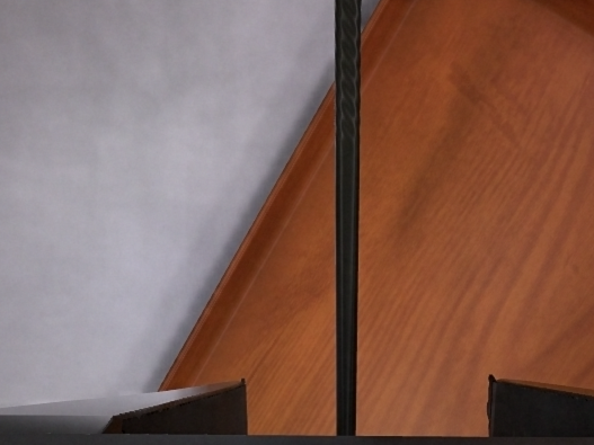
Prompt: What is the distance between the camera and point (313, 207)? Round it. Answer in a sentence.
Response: From the lens, point (313, 207) is about 0.20 m away.

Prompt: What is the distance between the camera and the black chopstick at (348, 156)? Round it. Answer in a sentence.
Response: From the lens, the black chopstick at (348, 156) is about 0.11 m away.

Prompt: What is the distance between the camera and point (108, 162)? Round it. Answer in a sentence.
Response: From the lens, point (108, 162) is about 0.21 m away.

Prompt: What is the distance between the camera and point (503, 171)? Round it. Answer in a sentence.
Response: From the lens, point (503, 171) is about 0.20 m away.

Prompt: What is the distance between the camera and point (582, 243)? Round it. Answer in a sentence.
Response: From the lens, point (582, 243) is about 0.20 m away.

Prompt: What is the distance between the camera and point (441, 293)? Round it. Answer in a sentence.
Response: From the lens, point (441, 293) is about 0.21 m away.

